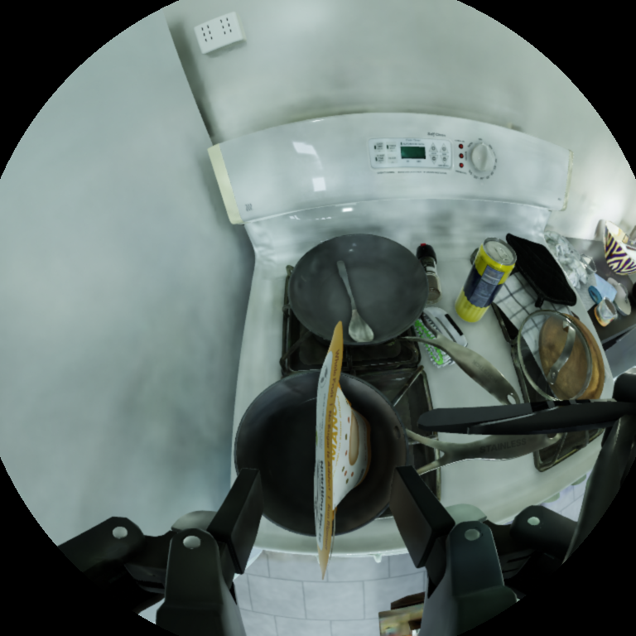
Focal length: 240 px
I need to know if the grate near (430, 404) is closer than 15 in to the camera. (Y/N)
Y
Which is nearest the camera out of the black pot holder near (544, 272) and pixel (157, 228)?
pixel (157, 228)
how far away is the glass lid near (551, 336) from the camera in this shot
approximately 9.7 in
